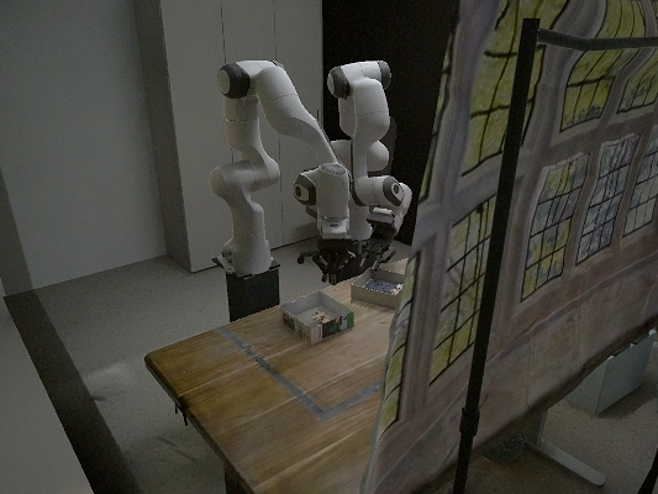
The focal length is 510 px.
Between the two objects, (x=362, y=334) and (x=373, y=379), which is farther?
(x=362, y=334)

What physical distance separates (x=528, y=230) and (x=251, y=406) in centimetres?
70.7

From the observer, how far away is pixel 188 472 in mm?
2087

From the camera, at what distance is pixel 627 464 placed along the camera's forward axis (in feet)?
6.987

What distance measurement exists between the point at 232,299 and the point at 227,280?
0.233 feet

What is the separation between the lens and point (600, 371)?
7.600 feet

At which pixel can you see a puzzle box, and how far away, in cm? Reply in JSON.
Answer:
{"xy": [296, 311], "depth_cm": 153.6}

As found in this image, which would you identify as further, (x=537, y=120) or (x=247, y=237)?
(x=247, y=237)

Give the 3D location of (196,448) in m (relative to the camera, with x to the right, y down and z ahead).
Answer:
(-0.569, 0.869, 2.204)

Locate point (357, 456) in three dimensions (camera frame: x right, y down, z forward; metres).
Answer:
(0.057, 0.421, 1.033)

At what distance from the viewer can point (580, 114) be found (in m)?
0.914

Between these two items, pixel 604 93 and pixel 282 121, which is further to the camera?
pixel 282 121

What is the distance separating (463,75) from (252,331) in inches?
40.34

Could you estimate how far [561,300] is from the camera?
116.1 cm

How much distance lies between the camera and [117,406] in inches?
96.42

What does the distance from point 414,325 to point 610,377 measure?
2.017m

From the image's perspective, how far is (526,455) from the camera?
2177mm

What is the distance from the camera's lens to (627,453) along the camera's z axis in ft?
7.169
